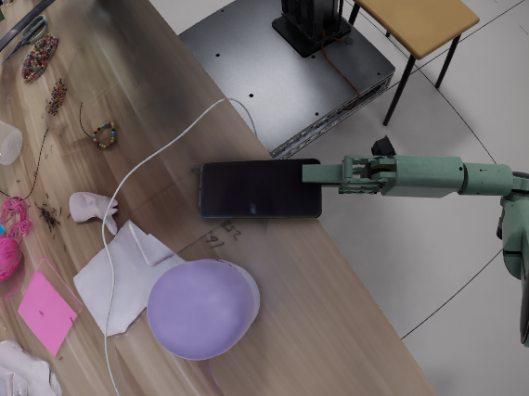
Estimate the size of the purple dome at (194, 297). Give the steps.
Actual size ~ 9.7 cm
Edge pixels: (167, 270), (237, 341)
Size in pixels = sqrt((237 - 167)**2 + (341 - 270)**2) = 100 px
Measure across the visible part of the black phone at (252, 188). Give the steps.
Actual size ~ 16.4 cm
Edge pixels: (200, 189), (321, 188)
Size in pixels = sqrt((321 - 200)**2 + (189 - 188)**2) = 121 px
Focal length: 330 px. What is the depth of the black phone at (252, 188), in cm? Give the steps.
Depth = focal length * actual size / size in pixels = 330 * 16.4 / 121 = 44.7 cm
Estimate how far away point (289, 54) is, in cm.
89.5
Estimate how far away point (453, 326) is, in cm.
101.8
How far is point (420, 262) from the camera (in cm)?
108.2
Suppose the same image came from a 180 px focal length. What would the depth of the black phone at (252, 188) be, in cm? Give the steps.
Depth = focal length * actual size / size in pixels = 180 * 16.4 / 121 = 24.4 cm
